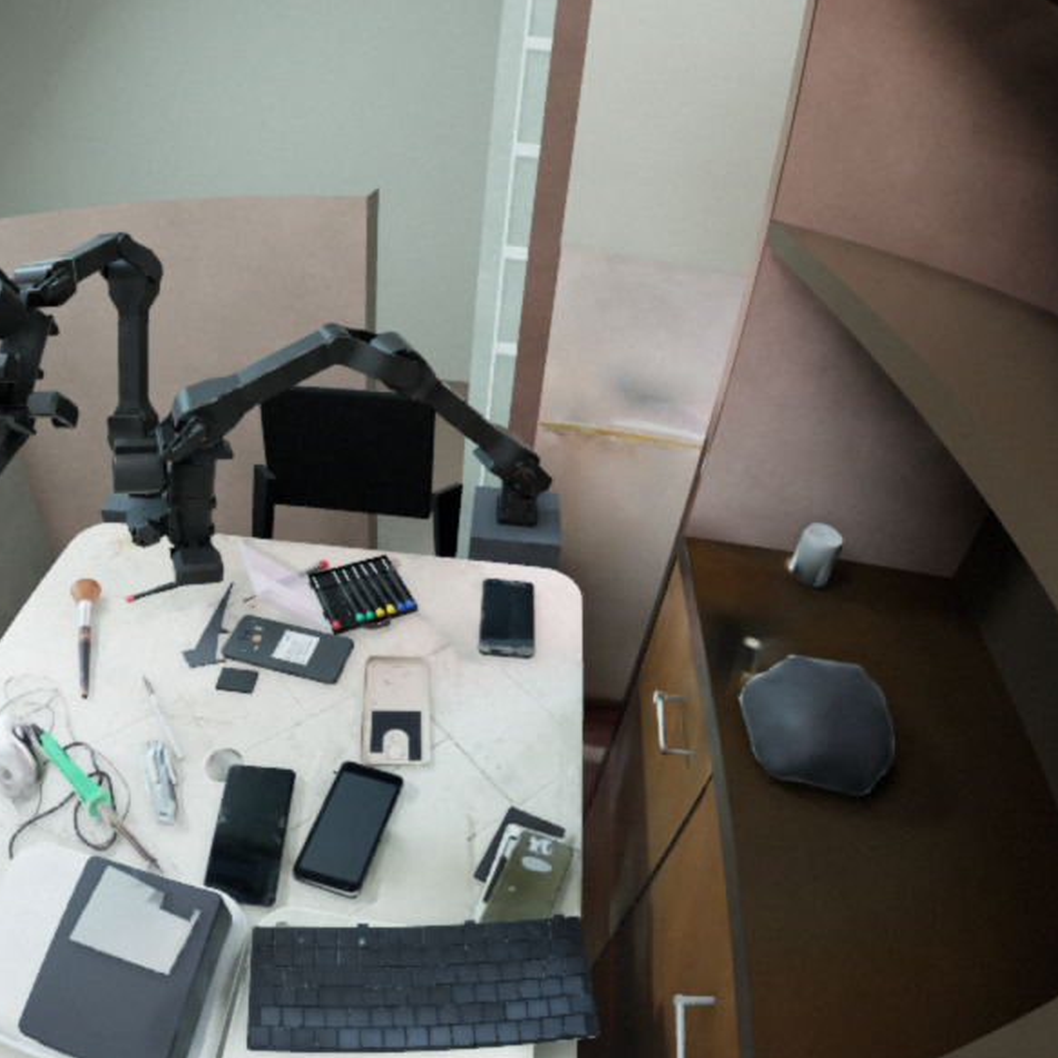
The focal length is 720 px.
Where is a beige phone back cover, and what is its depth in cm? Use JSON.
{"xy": [401, 714], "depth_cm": 82.8}
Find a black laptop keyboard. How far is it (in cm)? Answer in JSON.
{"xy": [378, 1002], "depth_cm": 54.2}
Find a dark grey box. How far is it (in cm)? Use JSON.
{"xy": [137, 944], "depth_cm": 50.9}
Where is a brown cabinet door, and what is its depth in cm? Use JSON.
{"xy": [650, 772], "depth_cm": 83.0}
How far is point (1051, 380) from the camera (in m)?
0.353
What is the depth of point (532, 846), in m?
0.702
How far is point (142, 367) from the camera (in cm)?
97.8
